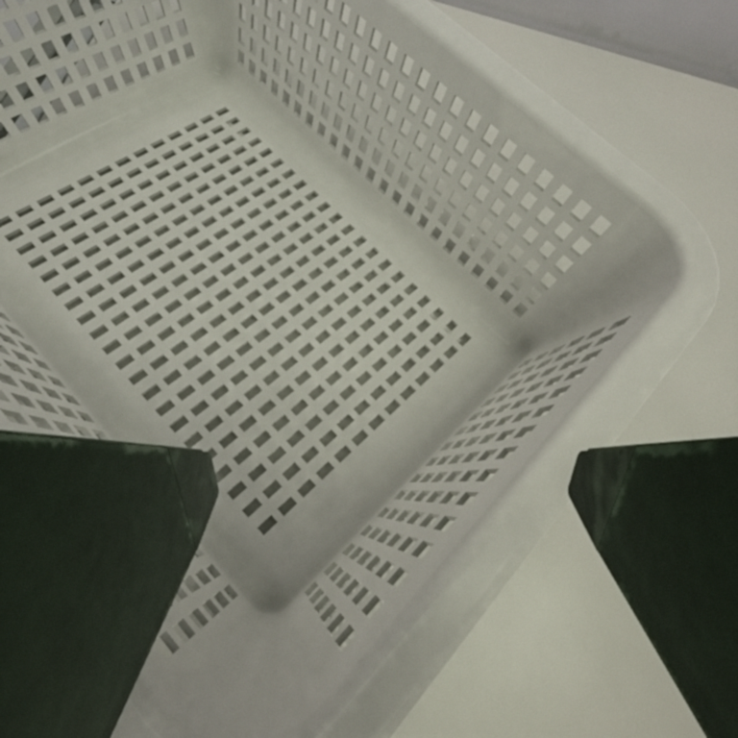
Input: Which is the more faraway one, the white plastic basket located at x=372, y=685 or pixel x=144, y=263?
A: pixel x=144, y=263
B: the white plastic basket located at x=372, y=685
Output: A
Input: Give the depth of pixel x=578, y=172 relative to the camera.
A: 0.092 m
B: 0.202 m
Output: B
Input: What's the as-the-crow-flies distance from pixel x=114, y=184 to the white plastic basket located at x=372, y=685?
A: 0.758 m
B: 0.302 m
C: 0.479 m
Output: B
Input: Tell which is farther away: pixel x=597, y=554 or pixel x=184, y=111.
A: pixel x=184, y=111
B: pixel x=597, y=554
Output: A
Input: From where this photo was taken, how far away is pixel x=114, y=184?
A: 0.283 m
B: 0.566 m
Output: A
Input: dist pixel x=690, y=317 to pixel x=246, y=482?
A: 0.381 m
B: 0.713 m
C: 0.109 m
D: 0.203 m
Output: D
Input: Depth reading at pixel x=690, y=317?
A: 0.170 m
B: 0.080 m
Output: A
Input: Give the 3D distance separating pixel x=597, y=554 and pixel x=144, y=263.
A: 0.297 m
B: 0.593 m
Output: A
